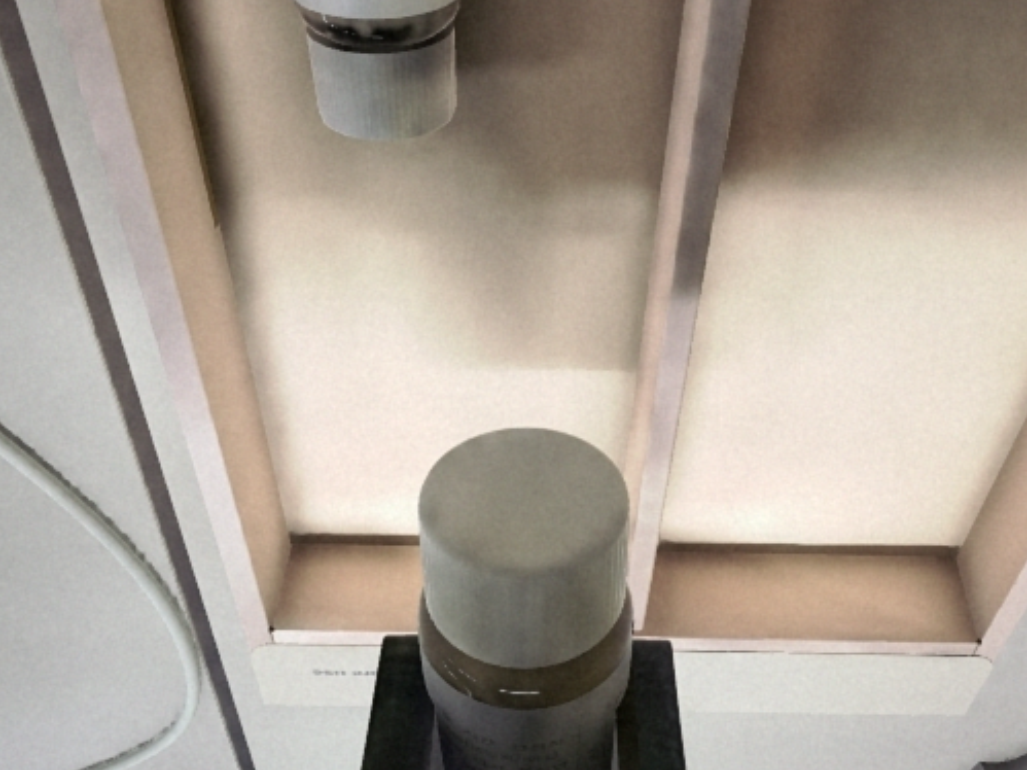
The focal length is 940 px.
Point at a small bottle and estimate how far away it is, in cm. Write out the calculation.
Position in the image: (486, 503)
Opposite edges: (417, 624), (633, 624)
Span in the image = 633 - 417 = 216 px
Real span ≈ 2.3 cm
Distance = focal length * real span / span in the image = 940 * 2.3 / 216 = 10.0 cm
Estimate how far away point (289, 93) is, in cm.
15.8
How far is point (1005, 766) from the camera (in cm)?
30.4
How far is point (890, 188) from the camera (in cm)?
17.0
